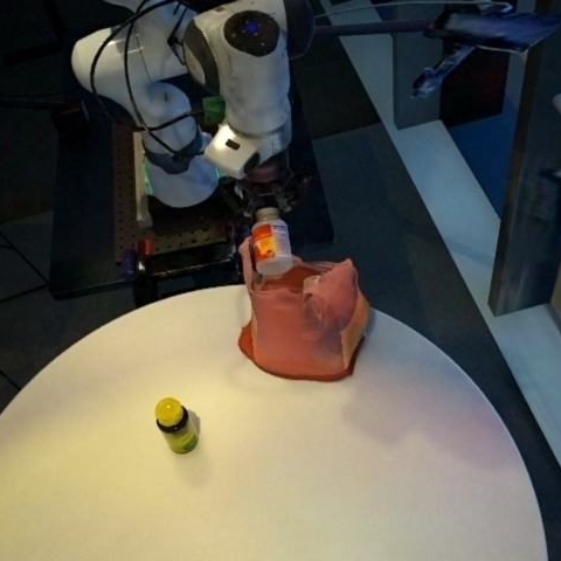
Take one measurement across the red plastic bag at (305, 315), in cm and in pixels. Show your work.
Physical size ≈ 19.4 cm
Endpoints: (251, 303), (365, 329)
Size in the image = √((365 − 251)² + (329 − 303)²) = 117 px
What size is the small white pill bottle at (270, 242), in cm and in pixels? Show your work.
Physical size ≈ 9.3 cm
Endpoints: (267, 215), (275, 274)
Size in the image = √((275 − 267)² + (274 − 215)²) = 60 px
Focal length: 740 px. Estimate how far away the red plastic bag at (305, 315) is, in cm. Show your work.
Distance = focal length × physical size / size in the image = 740 × 19.4 / 117 = 122.7 cm
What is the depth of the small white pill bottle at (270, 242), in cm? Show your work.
Distance = focal length × physical size / size in the image = 740 × 9.3 / 60 = 114.7 cm
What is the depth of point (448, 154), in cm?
294.9
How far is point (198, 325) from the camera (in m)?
1.327
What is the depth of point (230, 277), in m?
1.520
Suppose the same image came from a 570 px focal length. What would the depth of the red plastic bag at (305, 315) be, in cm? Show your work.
Distance = focal length × physical size / size in the image = 570 × 19.4 / 117 = 94.5 cm
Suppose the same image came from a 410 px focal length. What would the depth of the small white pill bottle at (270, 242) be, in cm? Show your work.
Distance = focal length × physical size / size in the image = 410 × 9.3 / 60 = 63.6 cm
